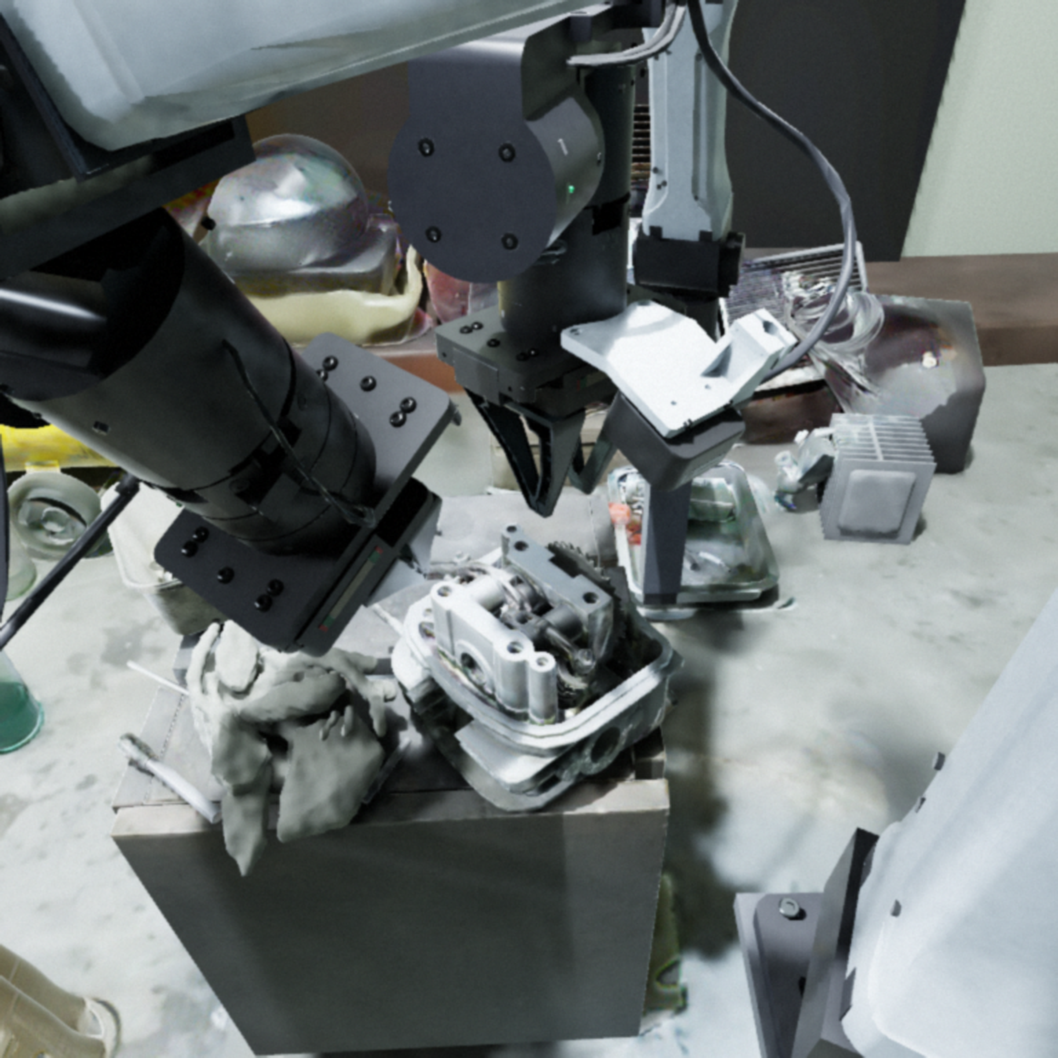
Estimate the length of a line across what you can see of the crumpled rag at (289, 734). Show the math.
Actual size: about 9.3 cm
Endpoints: (210, 755), (385, 709)
Size in the image = sqrt((385 - 210)^2 + (755 - 709)^2) = 181 px
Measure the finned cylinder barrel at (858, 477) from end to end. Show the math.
Actual size: about 18.1 cm
Endpoints: (779, 472), (931, 482)
Size in the image = sqrt((931 - 779)^2 + (482 - 472)^2) = 152 px
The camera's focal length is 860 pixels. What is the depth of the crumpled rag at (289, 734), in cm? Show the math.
Distance = focal length * actual size / size in the image = 860 * 9.3 / 181 = 44.2 cm
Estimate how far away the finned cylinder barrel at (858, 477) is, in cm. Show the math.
Distance = focal length * actual size / size in the image = 860 * 18.1 / 152 = 102.4 cm
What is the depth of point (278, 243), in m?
1.316
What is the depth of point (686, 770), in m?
0.860
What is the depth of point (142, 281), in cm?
19.4
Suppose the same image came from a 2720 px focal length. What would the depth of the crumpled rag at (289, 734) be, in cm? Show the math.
Distance = focal length * actual size / size in the image = 2720 * 9.3 / 181 = 139.8 cm
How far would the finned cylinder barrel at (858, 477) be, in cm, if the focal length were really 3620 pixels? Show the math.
Distance = focal length * actual size / size in the image = 3620 * 18.1 / 152 = 431.1 cm
